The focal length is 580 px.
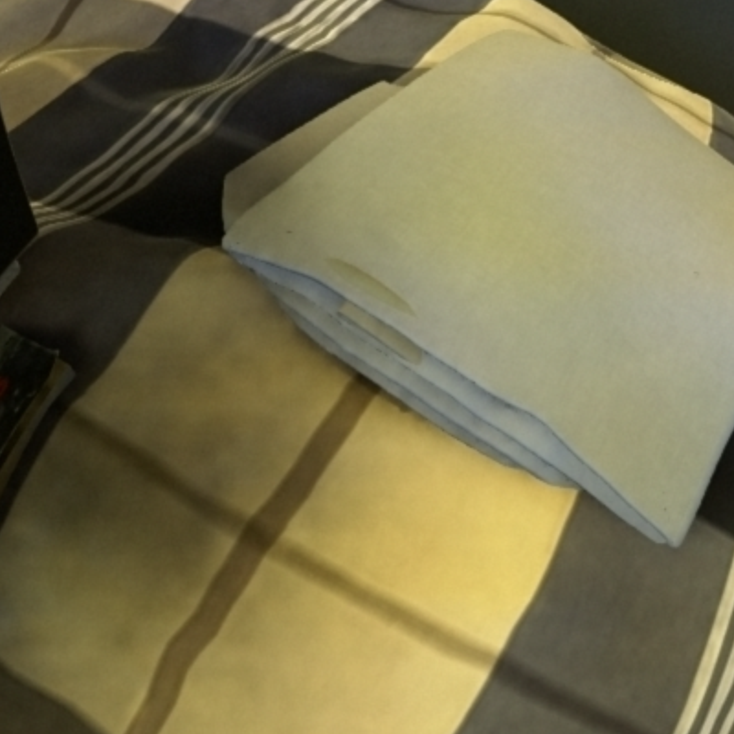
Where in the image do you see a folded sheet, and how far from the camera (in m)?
(523, 199), 0.199 m

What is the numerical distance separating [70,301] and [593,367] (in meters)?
0.174

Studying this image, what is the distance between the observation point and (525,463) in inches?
6.60

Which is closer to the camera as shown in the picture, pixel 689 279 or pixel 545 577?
pixel 545 577

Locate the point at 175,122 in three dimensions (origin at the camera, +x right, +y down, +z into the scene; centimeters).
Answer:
(-9.3, -12.1, 25.4)

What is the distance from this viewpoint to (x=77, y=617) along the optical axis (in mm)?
140

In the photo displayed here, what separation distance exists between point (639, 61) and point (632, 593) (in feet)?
4.957

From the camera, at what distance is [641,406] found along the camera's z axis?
0.557ft

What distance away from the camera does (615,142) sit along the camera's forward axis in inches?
8.59

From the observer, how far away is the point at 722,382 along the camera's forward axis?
17.1 centimetres

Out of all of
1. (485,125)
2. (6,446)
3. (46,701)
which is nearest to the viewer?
(46,701)

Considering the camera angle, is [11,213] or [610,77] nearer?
[11,213]

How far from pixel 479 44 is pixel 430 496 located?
0.698 ft

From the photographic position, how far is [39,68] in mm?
263

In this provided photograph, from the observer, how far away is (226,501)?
16.1 cm

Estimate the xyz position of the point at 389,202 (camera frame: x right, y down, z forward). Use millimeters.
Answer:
(7, -57, 193)

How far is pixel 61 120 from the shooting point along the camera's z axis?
25.4 cm

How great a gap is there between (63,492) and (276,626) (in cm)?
7.7
